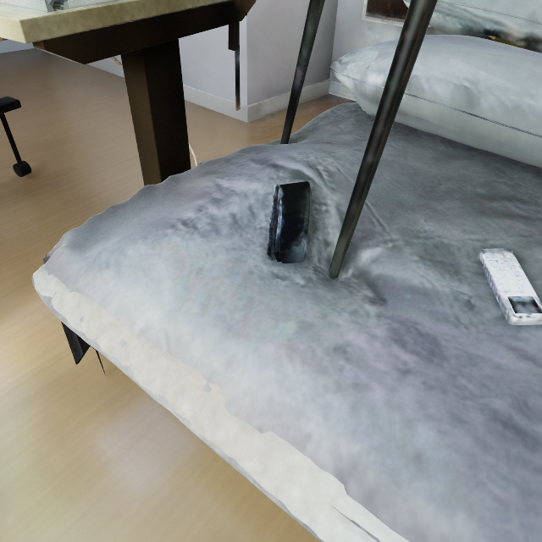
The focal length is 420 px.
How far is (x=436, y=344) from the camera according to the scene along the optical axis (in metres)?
0.505

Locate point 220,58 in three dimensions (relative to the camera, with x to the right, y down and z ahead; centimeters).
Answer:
(-26.8, -113.1, 225.6)

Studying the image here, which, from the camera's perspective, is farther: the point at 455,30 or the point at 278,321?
the point at 455,30

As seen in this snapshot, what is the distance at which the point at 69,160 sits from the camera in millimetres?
1905

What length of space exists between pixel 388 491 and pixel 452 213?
469mm

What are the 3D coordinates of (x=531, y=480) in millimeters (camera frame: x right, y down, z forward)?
(233, 188, 380)

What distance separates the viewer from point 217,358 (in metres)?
0.513

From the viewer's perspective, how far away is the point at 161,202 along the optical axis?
29.06 inches

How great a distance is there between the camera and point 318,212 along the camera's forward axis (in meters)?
0.688

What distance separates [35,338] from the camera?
110.0 centimetres

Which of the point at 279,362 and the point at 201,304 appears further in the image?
the point at 201,304

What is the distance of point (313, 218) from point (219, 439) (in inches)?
14.23

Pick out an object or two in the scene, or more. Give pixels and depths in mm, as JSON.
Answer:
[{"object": "small black case", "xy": [294, 212], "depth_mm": 649}, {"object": "white remote control", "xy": [514, 295], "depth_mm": 542}]

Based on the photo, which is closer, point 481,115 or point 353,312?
point 353,312

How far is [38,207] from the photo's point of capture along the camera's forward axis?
5.215 ft

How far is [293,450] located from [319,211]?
0.381 meters

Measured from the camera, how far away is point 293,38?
2325mm

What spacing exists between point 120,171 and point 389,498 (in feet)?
5.738
